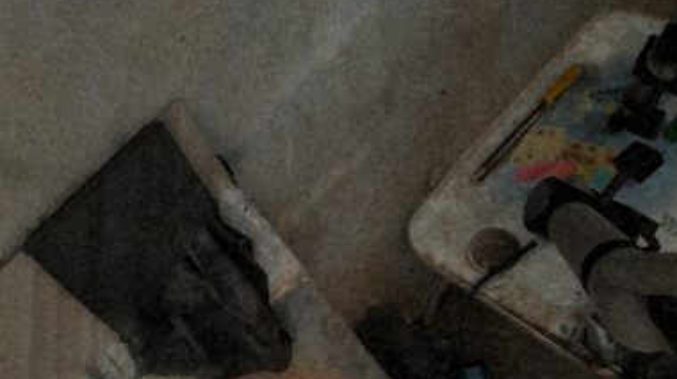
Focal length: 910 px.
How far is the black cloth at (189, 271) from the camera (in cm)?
96.2
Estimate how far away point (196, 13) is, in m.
0.940
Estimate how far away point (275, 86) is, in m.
1.076
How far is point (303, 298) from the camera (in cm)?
109.4
